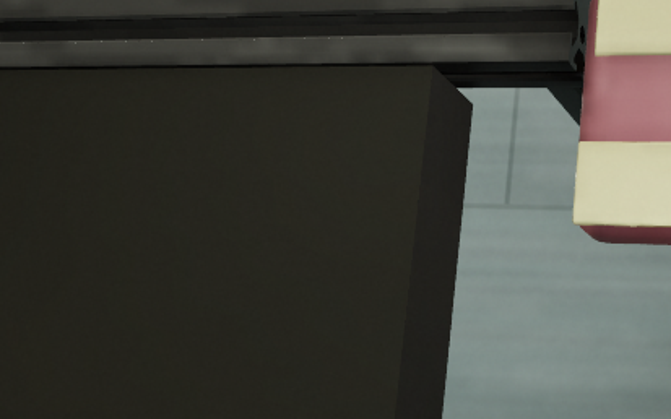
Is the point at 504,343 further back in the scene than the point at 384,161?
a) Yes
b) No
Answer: a)
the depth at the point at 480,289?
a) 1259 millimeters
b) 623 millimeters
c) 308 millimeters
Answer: a)
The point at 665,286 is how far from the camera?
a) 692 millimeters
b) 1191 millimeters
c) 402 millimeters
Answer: b)
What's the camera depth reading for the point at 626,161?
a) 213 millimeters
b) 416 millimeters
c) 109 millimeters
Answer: b)
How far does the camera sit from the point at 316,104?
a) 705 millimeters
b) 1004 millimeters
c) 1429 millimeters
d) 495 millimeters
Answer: d)
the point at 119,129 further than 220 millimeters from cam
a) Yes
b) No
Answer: a)
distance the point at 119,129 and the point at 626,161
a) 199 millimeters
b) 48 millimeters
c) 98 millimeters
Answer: a)
